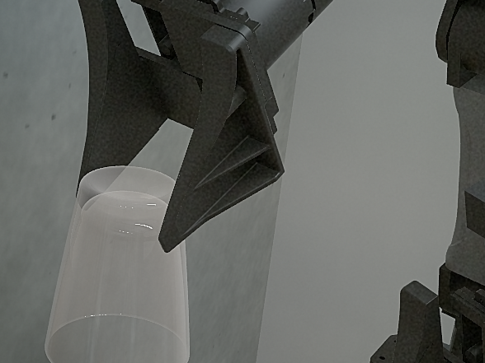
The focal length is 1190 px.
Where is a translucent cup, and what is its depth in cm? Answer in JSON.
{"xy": [114, 269], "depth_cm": 63.3}
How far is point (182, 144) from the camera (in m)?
1.55
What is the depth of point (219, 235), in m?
1.74
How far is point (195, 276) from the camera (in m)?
1.71
